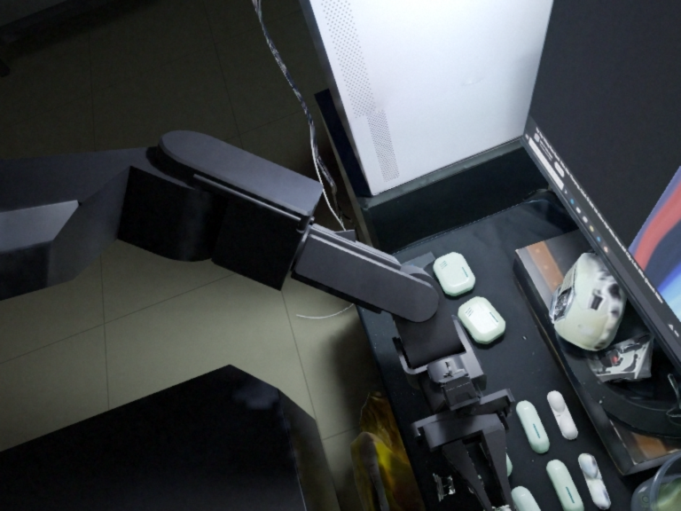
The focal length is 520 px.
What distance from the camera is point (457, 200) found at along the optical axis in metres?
0.76

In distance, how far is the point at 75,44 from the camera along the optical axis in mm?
1720

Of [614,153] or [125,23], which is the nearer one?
[614,153]

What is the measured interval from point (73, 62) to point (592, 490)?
1811mm

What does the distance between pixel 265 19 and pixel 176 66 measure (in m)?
0.30

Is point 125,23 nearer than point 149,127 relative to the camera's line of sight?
No

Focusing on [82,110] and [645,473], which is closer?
[645,473]

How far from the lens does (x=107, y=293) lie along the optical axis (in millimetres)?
1186

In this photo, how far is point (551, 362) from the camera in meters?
0.64

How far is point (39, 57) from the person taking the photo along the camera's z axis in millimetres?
1731

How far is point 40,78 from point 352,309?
4.443 ft

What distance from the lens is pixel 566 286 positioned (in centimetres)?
58.3

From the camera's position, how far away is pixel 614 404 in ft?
1.75

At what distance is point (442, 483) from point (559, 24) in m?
0.50

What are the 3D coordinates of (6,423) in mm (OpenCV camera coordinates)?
(-692, 348, 1077)

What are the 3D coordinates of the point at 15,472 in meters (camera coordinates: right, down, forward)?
(-0.473, 0.316, 0.757)

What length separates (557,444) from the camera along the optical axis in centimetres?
59.5
